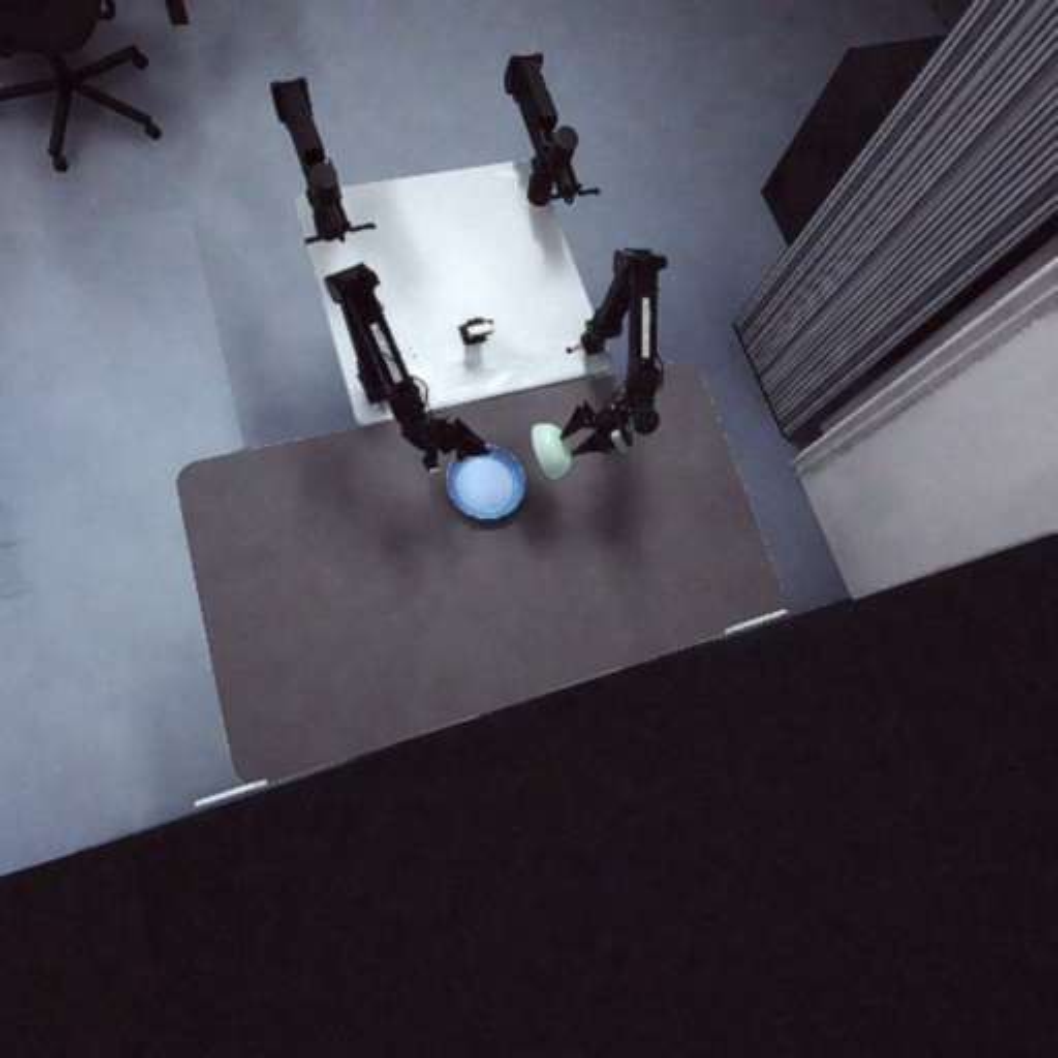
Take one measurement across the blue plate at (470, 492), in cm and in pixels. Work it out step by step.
True size ≈ 19.6 cm
Opposite edges: (446, 481), (524, 481)
Apparent size = 524 - 446 = 78 px
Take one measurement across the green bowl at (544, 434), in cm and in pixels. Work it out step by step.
True size ≈ 12.4 cm
Opposite edges: (539, 423), (563, 471)
Apparent size = sqrt((563 - 539)^2 + (471 - 423)^2) = 54 px
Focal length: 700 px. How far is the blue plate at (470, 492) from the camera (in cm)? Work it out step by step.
Depth = focal length * true size / apparent size = 700 * 19.6 / 78 = 175.9 cm
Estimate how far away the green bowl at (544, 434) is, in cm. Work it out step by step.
Depth = focal length * true size / apparent size = 700 * 12.4 / 54 = 160.7 cm
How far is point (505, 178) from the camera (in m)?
2.034
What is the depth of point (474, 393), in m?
1.832
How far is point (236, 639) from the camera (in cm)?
156.7
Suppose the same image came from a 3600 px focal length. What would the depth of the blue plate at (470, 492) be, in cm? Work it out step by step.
Depth = focal length * true size / apparent size = 3600 * 19.6 / 78 = 904.6 cm
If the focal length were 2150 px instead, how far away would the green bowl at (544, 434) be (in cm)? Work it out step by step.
Depth = focal length * true size / apparent size = 2150 * 12.4 / 54 = 493.7 cm
